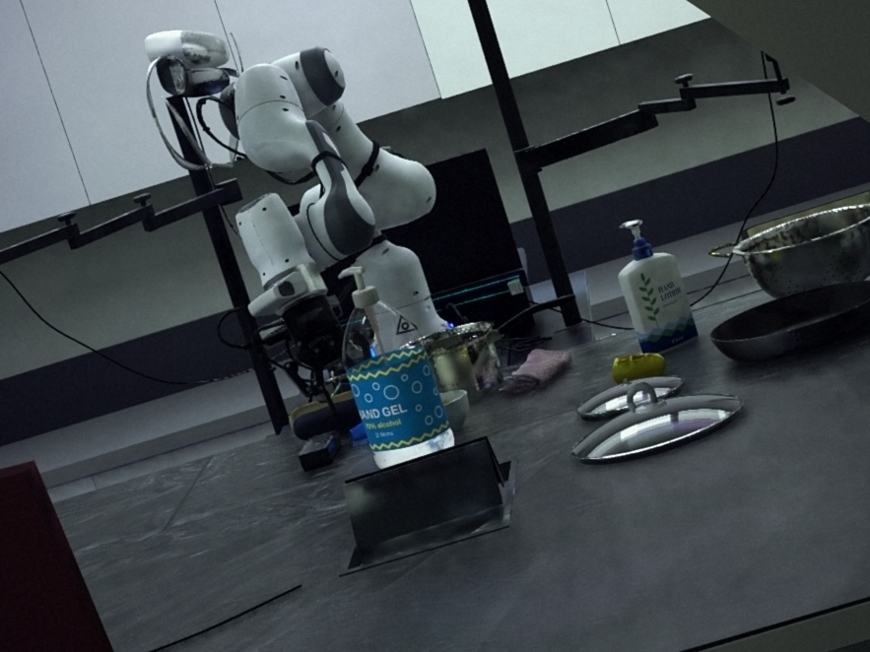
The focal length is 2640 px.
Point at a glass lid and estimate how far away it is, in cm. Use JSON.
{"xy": [614, 440], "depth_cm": 351.2}
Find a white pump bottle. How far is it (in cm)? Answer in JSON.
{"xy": [664, 322], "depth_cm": 411.0}
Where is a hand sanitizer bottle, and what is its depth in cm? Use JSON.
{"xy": [401, 416], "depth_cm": 382.2}
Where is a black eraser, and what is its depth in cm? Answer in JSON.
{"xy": [314, 455], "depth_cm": 406.5}
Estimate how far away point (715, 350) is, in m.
4.020
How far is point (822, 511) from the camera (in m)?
2.952
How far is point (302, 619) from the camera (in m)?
3.192
